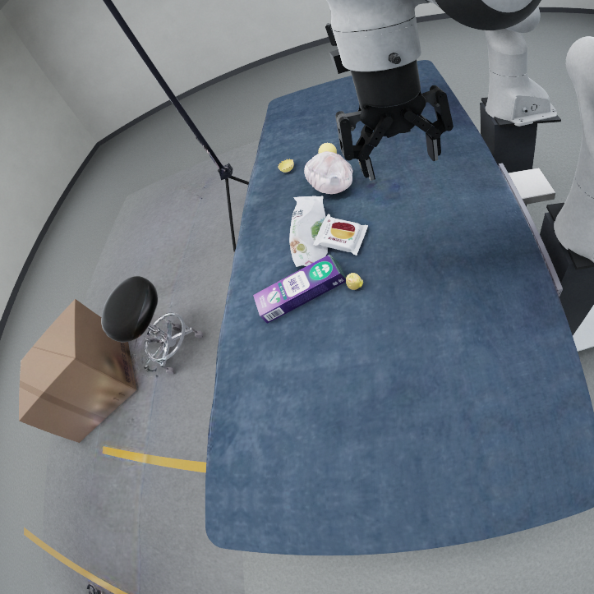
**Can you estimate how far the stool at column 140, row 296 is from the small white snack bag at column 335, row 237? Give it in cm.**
103.3 cm

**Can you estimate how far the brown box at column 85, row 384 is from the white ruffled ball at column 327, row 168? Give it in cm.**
160.2 cm

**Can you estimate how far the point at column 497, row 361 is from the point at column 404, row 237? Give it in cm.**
32.4 cm

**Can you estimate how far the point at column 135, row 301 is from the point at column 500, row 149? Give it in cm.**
147.9 cm

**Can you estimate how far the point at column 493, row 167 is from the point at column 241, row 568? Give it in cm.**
163.6 cm

